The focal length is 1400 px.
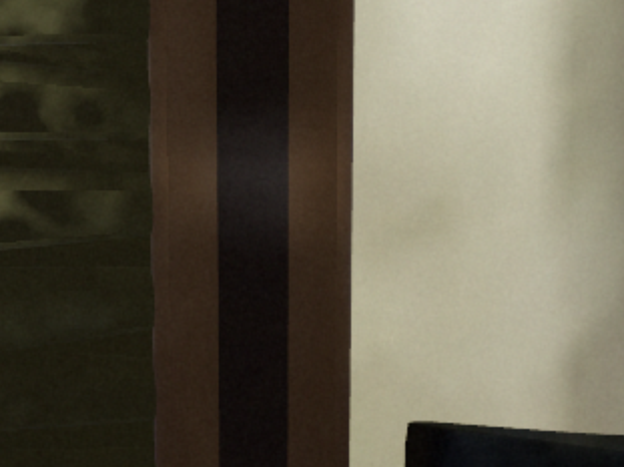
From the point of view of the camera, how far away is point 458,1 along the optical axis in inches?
5.37

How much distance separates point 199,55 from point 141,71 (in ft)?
0.040

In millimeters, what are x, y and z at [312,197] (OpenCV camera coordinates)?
(0, -3, 100)

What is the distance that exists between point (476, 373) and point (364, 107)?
30 mm

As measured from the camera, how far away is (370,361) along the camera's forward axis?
0.145m

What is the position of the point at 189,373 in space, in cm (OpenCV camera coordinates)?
(-0.9, 1.0, 10.2)

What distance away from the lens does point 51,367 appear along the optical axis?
104 millimetres

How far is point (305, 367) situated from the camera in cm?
10.3

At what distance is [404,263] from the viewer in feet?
0.467

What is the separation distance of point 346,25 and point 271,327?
0.073ft

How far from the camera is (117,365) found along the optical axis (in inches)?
4.17

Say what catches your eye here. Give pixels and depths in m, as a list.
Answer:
- brown wooden shoe brush [171, 271]: 0.101 m

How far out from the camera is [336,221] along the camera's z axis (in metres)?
0.101

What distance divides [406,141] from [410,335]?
0.020 meters

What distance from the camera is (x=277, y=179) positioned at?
9.8cm
